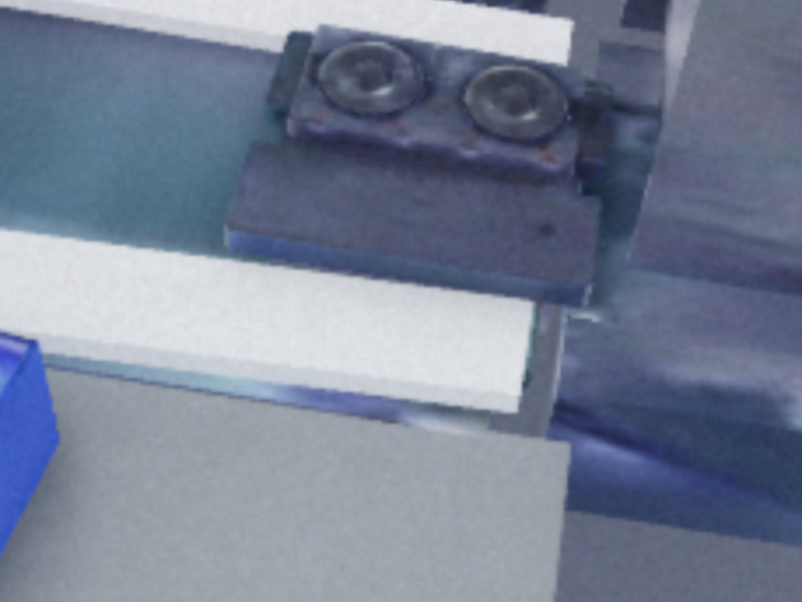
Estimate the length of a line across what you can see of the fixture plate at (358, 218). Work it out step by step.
True size ≈ 13.2 cm
Opposite edges: (277, 139), (577, 189)
Apparent size = √((577 − 277)² + (189 − 139)²) = 304 px
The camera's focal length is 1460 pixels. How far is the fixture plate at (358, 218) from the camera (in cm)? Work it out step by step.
Depth = focal length × true size / apparent size = 1460 × 13.2 / 304 = 63.4 cm
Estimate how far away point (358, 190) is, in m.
0.619
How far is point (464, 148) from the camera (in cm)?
63.1
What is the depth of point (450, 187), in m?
0.627
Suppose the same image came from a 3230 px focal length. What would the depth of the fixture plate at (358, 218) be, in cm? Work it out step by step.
Depth = focal length × true size / apparent size = 3230 × 13.2 / 304 = 140.2 cm
